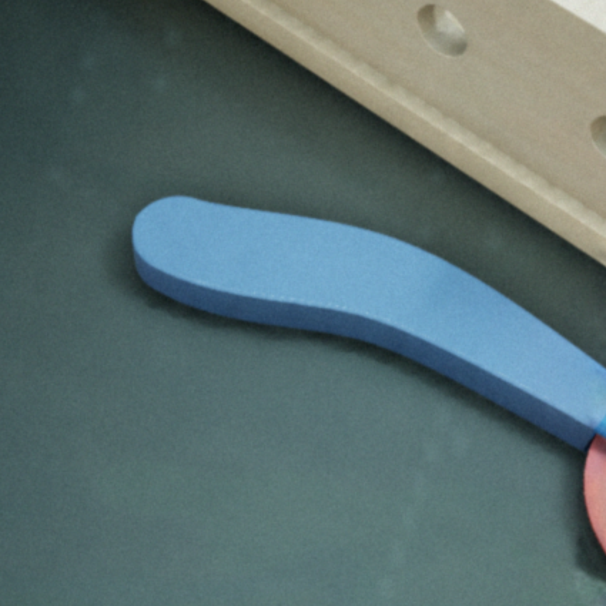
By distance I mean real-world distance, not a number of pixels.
line length point (283, 160) to point (271, 568): 11 cm.
nearer to lens (point (130, 200) / point (245, 549)): Point (245, 549).
depth of point (301, 378): 32 cm.
camera range to point (234, 230): 32 cm.
viewer distance to point (271, 568): 29 cm.
